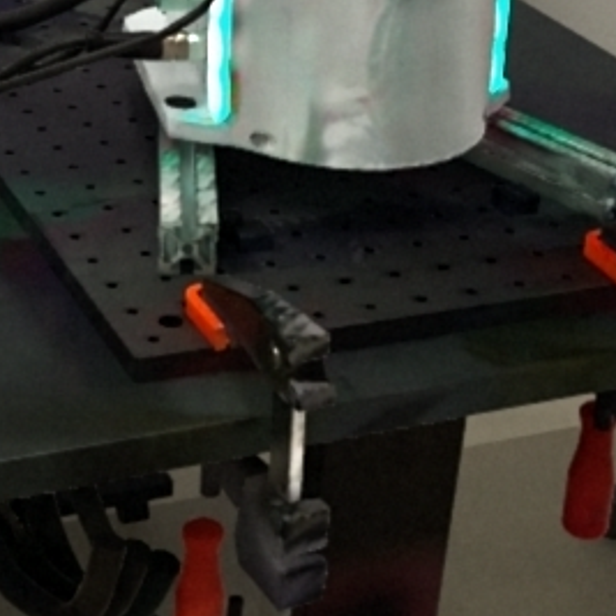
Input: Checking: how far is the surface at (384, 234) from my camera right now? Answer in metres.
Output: 0.821 m
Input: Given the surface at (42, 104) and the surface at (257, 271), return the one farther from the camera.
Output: The surface at (42, 104)
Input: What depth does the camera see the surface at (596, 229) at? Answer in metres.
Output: 0.846 m
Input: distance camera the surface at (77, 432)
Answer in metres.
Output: 0.666 m
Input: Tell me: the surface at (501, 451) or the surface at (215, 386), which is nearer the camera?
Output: The surface at (215, 386)
